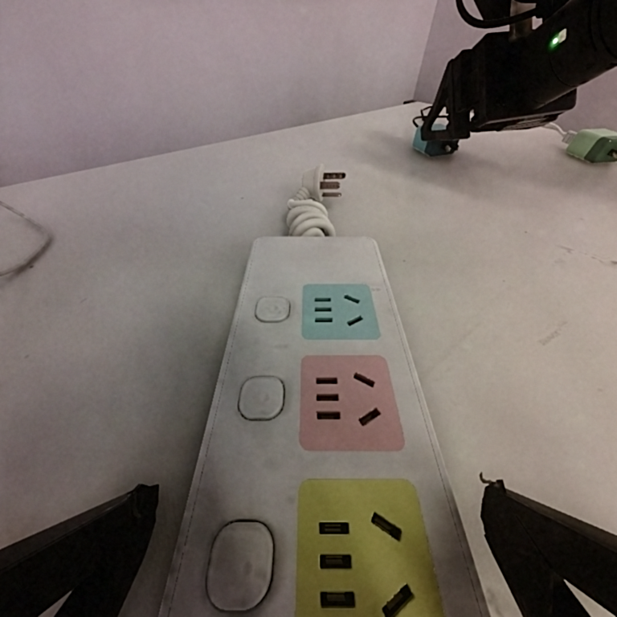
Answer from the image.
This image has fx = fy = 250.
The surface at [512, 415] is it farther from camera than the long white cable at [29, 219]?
No

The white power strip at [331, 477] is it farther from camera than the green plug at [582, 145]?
No

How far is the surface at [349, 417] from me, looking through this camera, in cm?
About 8.5 cm.

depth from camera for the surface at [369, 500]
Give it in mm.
About 70 mm.

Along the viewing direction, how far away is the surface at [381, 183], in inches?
I'd estimate 10.9 in.

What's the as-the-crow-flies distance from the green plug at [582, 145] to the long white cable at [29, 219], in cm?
I'd say 62.1 cm.

